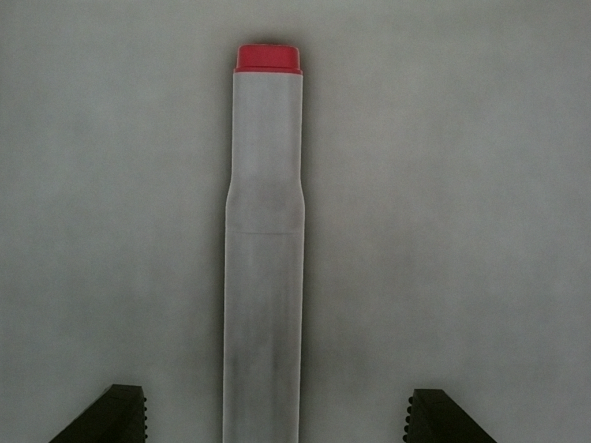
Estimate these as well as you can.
[INFO] measured depth of the white marker pen seen at [270, 306]: 124 millimeters
[INFO] straight-line distance the spot at pixel [7, 289] to the white marker pen seen at [270, 306]: 61 millimeters
[INFO] 3D dist the spot at pixel [133, 353] to the spot at pixel [247, 131]: 58 millimeters
[INFO] the spot at pixel [500, 329] distance from lens: 143 millimeters
[INFO] range to the spot at pixel [7, 289]: 138 millimeters
[INFO] the spot at pixel [133, 353] distance to camera: 141 millimeters
[INFO] spatial distance the spot at pixel [33, 126] to the spot at pixel [586, 331]: 133 millimeters
